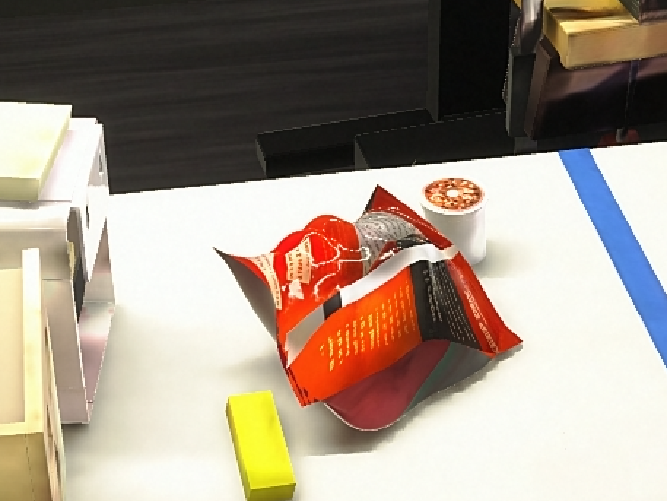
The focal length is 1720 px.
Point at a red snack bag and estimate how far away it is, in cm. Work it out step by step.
Position in the image: (359, 341)
Edges: (322, 214), (425, 398)
Apparent size = √((425 - 322)² + (398 - 214)²) = 211 px
Physical size ≈ 12.1 cm
Depth = focal length · physical size / apparent size = 1720 · 12.1 / 211 = 98.6 cm
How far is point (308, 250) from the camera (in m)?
0.991
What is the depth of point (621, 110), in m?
1.261
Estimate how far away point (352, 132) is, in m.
2.490
